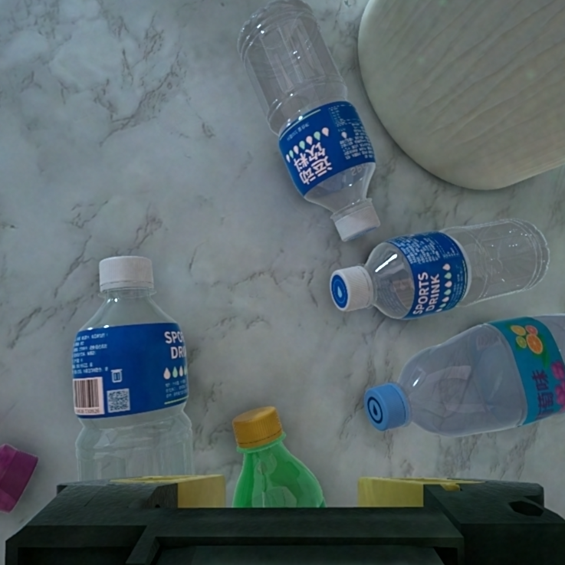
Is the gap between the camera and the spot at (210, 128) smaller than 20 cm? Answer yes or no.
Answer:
No.
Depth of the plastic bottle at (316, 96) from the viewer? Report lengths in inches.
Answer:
11.0 in.
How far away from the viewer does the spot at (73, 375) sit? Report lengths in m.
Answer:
0.221 m.
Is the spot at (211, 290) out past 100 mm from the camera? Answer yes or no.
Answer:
Yes.
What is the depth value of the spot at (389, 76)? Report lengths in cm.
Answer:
33.0 cm.
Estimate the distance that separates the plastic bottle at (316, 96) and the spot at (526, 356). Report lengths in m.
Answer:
0.249 m.
